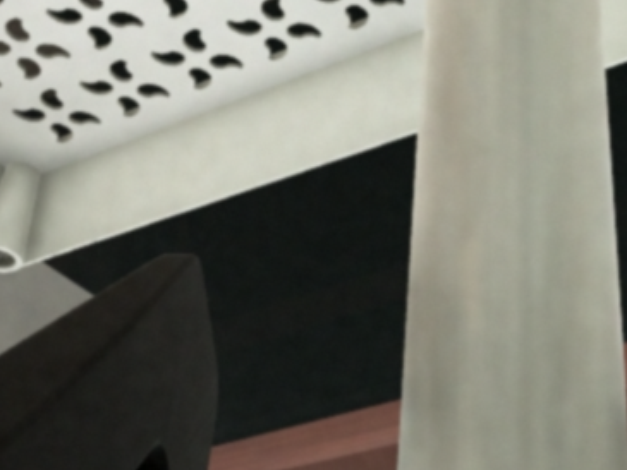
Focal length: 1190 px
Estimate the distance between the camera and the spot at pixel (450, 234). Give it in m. Approx. 0.088 metres
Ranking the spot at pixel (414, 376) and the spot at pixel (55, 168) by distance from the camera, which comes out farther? The spot at pixel (55, 168)
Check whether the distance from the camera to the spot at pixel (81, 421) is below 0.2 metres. Yep
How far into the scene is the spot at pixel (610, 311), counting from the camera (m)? Approx. 0.086 metres
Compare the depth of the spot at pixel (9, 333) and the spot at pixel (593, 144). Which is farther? The spot at pixel (9, 333)
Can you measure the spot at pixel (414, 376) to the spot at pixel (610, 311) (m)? Approx. 0.015 metres
